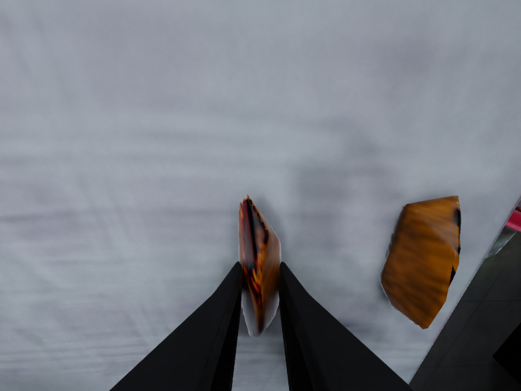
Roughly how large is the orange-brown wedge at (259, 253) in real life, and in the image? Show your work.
True size ≈ 5.7 cm
Edges: (258, 209), (261, 334)
Apparent size = sqrt((261 - 258)^2 + (334 - 209)^2) = 125 px
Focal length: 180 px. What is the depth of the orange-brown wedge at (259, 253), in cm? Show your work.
Depth = focal length * true size / apparent size = 180 * 5.7 / 125 = 8.2 cm
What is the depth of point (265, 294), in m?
0.079
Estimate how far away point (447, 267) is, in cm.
9.5
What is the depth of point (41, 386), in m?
0.178
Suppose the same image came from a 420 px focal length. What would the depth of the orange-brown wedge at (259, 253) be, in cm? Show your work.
Depth = focal length * true size / apparent size = 420 * 5.7 / 125 = 19.2 cm
